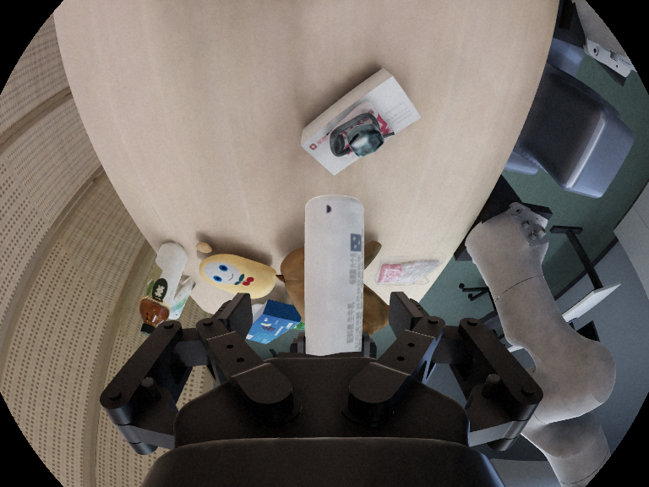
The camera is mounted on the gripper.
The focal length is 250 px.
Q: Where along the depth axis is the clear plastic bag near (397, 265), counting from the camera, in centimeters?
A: The depth is 50.8 centimeters.
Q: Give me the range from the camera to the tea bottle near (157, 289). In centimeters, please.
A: 38.7 centimeters.
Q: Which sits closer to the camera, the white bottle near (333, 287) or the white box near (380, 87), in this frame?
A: The white bottle sits closer.
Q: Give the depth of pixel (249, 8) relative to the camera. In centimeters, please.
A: 16.6 centimeters.
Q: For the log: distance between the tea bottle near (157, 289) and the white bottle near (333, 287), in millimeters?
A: It's about 388 millimeters.
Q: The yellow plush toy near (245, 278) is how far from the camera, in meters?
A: It's about 0.448 meters away.
